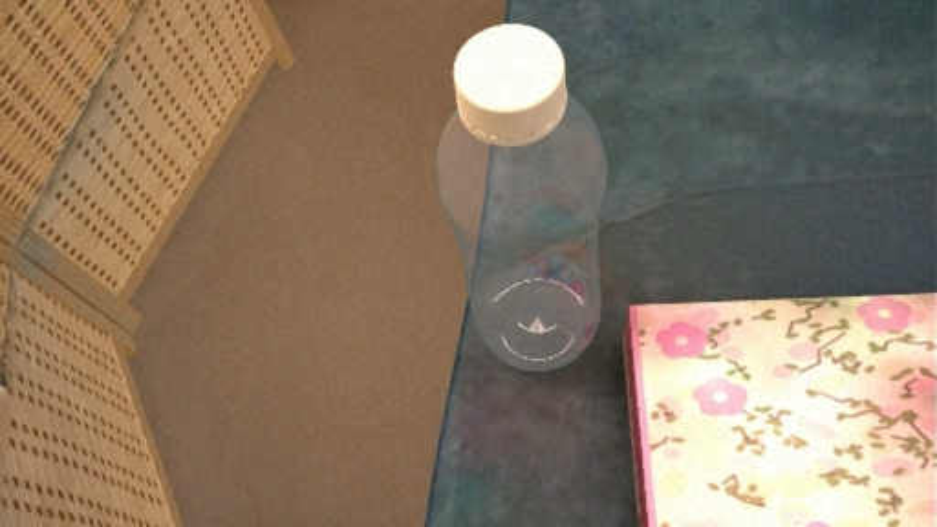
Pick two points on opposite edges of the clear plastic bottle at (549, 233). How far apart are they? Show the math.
True size ≈ 4.7 cm
Edges: (459, 245), (598, 227)
Apparent size = √((598 - 459)² + (245 - 227)²) = 140 px
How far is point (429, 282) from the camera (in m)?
1.210
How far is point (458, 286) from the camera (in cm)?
120.2
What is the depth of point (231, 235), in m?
1.286
